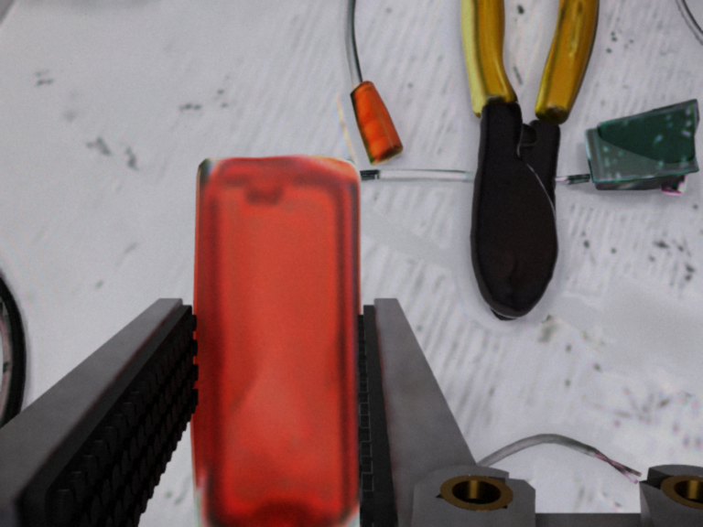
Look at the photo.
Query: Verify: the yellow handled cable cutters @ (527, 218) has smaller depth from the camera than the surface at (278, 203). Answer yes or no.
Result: no
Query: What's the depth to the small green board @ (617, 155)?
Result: In camera coordinates, the small green board @ (617, 155) has a depth of 25.5 cm.
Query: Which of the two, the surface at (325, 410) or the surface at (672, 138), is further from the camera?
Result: Checking the surface at (325, 410) against the surface at (672, 138), the farther from the camera turns out to be the surface at (672, 138).
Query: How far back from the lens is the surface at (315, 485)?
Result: Along the camera's viewing axis, the surface at (315, 485) is 14.8 cm out.
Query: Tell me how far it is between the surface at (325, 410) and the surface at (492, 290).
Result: The surface at (325, 410) and the surface at (492, 290) sit about 10.7 cm from each other.
